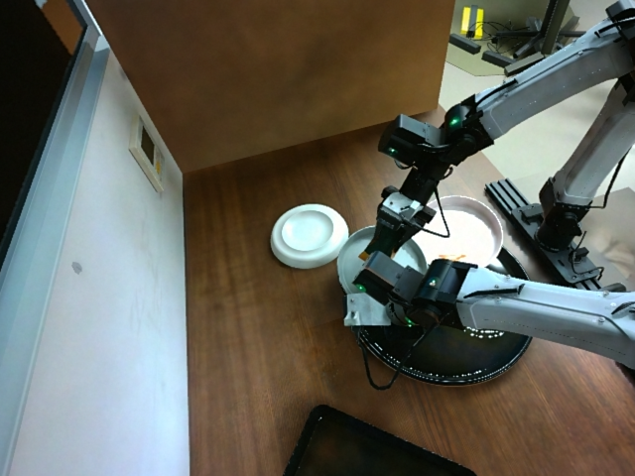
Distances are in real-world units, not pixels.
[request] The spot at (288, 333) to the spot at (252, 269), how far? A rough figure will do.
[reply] 18 cm
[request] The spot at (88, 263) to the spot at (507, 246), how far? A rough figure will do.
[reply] 76 cm
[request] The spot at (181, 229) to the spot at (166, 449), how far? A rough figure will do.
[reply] 51 cm
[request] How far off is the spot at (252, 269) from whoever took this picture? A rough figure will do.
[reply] 84 cm
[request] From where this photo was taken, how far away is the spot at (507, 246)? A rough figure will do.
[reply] 79 cm
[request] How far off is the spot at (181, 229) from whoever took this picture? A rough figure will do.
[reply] 92 cm
